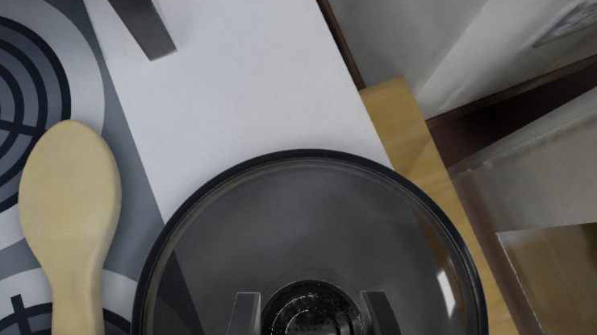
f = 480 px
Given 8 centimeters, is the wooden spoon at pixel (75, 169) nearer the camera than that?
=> no
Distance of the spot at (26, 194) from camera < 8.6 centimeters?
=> no
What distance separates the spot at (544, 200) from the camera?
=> 68.6 centimeters
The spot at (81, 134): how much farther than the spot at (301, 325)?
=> 4.9 centimeters
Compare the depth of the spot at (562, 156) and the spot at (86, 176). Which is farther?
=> the spot at (562, 156)
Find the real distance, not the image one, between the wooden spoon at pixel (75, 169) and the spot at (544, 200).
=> 66.7 centimeters
